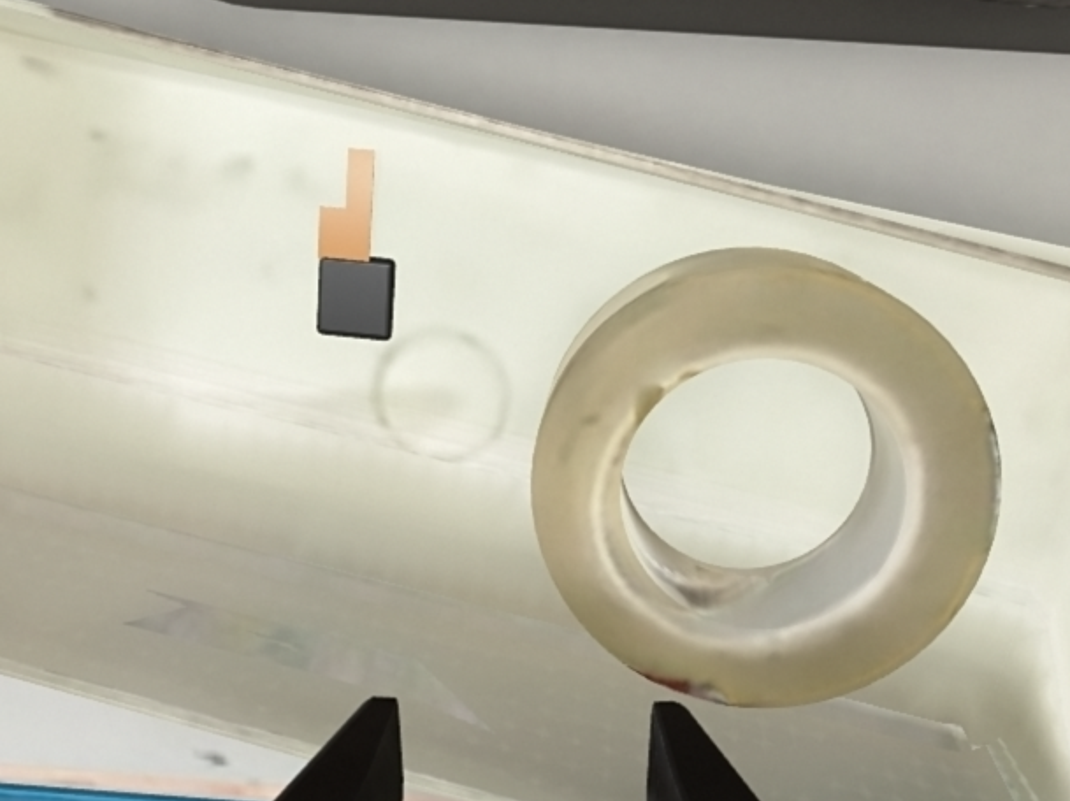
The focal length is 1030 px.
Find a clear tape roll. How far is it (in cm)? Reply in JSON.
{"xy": [638, 591], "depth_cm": 14.3}
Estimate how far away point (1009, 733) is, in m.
0.16
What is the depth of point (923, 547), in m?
0.14
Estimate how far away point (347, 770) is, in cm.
8.6
